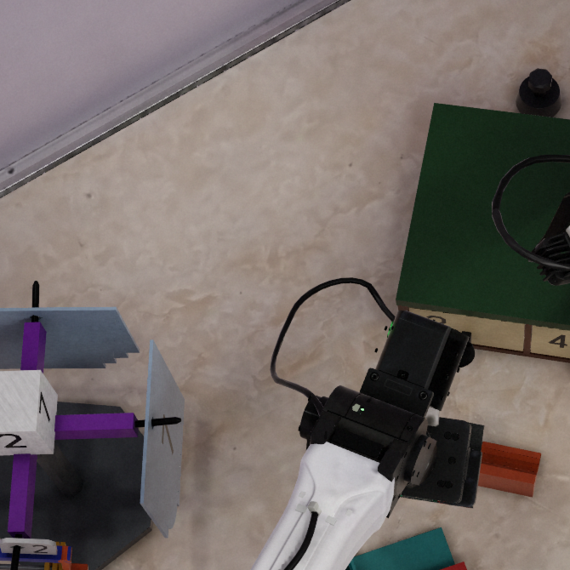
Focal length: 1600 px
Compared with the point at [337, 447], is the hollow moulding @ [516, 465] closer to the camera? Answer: nope
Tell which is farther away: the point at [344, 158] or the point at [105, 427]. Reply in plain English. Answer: The point at [344, 158] lies farther out.
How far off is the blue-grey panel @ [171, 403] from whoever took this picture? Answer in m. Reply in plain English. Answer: Its depth is about 1.41 m.
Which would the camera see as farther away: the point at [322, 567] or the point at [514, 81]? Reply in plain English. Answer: The point at [514, 81] is deeper.
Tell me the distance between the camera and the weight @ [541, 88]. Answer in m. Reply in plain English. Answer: Estimated at 1.57 m.
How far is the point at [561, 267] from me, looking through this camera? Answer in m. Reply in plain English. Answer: Maybe 1.19 m.
